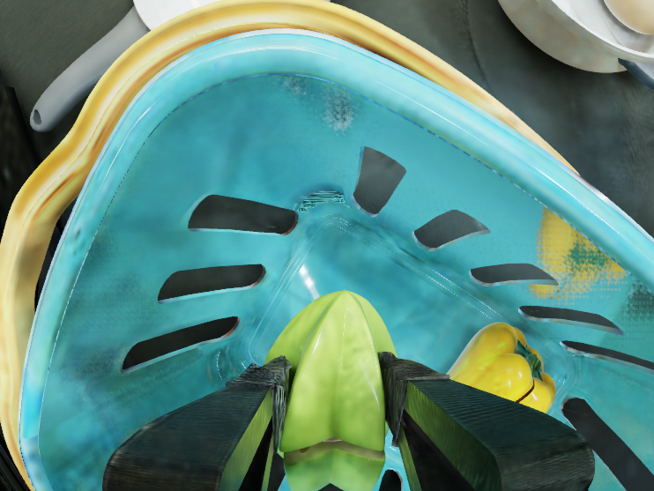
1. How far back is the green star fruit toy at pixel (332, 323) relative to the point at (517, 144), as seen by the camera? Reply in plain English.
The difference in camera distance, the green star fruit toy at pixel (332, 323) minus the point at (517, 144), is 1.9 in.
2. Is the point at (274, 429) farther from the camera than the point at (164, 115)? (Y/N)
Y
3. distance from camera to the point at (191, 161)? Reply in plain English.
The scene depth at the point at (191, 161) is 4.2 in.
